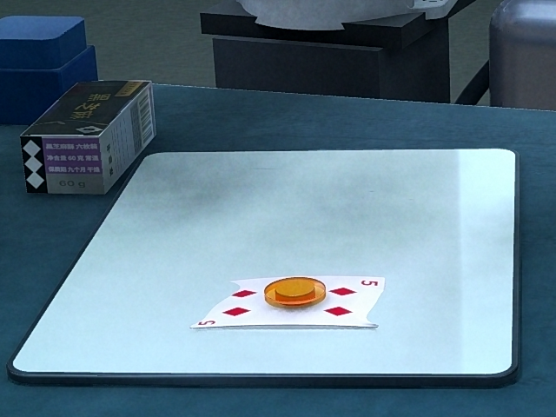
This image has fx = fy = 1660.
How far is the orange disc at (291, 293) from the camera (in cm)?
78.9
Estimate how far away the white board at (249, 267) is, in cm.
83.6
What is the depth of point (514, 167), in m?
0.953
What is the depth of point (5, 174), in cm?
100.2
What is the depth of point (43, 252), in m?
0.880
